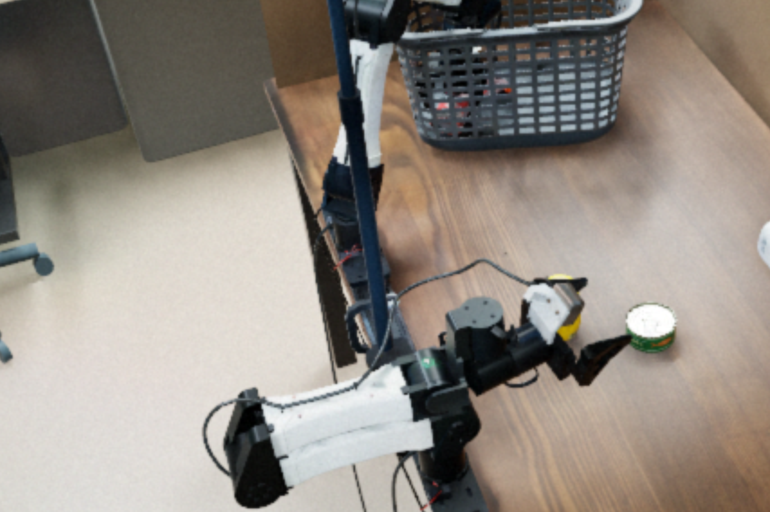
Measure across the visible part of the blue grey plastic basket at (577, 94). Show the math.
Actual span ≈ 37.9 cm
Opposite edges: (397, 50), (625, 36)
Apparent span = √((625 - 397)² + (50 - 36)²) = 228 px
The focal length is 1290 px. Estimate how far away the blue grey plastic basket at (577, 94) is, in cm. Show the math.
Distance = focal length × actual span / apparent span = 1290 × 37.9 / 228 = 214.4 cm
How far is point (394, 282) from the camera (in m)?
2.098
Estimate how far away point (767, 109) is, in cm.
228.4
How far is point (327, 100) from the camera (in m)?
2.495
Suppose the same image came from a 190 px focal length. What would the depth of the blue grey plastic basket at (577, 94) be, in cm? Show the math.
Distance = focal length × actual span / apparent span = 190 × 37.9 / 228 = 31.6 cm
